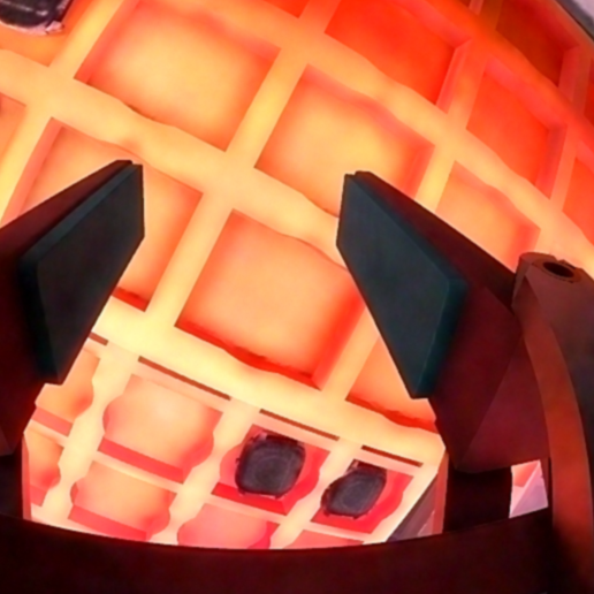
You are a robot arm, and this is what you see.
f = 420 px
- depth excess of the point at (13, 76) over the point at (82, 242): 8.6 cm
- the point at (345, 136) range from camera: 20.8 cm
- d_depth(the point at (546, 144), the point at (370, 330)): 4.1 cm
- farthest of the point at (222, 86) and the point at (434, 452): the point at (434, 452)
